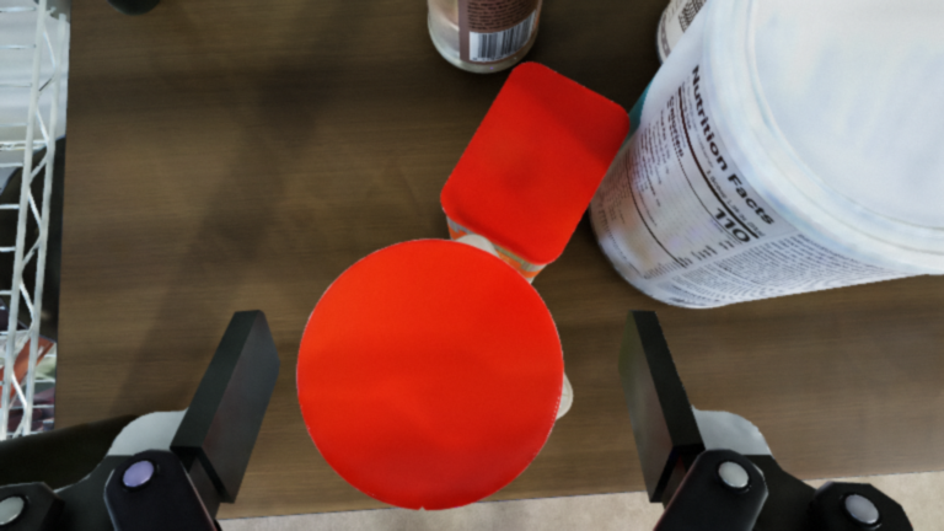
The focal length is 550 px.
side offset from the fingertips to the spot at <570, 6> = Right: 5.7 cm
the spot at <76, 298> along-axis offset from the gripper tips = 8.4 cm
fingertips → the spot at <342, 172> = 14.6 cm
fingertip-to-spot at <76, 298> lateral offset = Left: 18.2 cm
TCP to the spot at <570, 6> along tool axis = 19.5 cm
